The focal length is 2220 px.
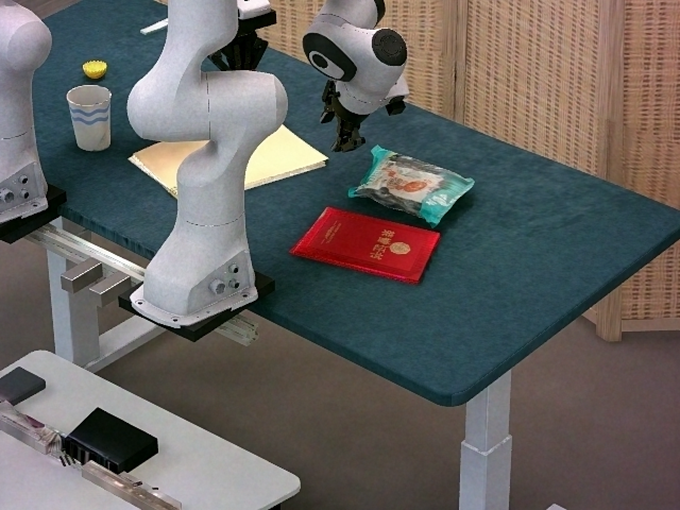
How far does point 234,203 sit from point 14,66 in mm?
471

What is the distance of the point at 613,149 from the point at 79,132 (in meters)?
1.208

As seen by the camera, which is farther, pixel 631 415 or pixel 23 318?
pixel 23 318

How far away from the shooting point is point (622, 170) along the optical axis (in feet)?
15.603

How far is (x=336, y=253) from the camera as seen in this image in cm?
386.1

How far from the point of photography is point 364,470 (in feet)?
14.990

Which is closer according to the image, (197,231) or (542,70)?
(197,231)

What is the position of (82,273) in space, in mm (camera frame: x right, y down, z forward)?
(-452, 33, 3892)

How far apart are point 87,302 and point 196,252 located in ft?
3.853

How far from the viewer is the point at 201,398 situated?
4.784 m

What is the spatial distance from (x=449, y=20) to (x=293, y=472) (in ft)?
3.753

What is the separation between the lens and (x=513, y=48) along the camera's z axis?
16.085 ft

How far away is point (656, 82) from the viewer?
15.288 feet

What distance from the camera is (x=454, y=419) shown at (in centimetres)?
471.9

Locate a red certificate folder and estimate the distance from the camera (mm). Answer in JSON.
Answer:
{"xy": [407, 257], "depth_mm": 3847}

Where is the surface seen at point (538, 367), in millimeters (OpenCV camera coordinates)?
(436, 247, 4883)

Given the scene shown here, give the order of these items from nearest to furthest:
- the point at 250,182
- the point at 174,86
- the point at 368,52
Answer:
the point at 174,86, the point at 368,52, the point at 250,182

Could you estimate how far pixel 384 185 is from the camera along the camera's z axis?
3.997m
